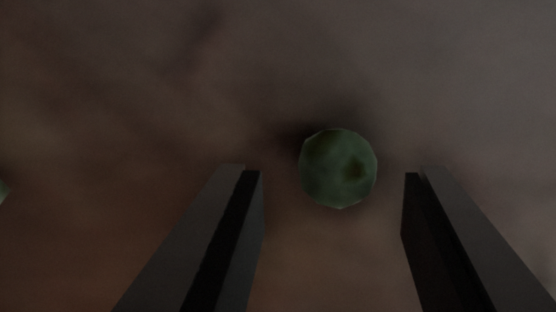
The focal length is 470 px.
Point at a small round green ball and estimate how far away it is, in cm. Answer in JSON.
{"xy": [349, 179], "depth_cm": 7.2}
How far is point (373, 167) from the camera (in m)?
0.077
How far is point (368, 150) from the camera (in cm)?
7.6
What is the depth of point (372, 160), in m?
0.077
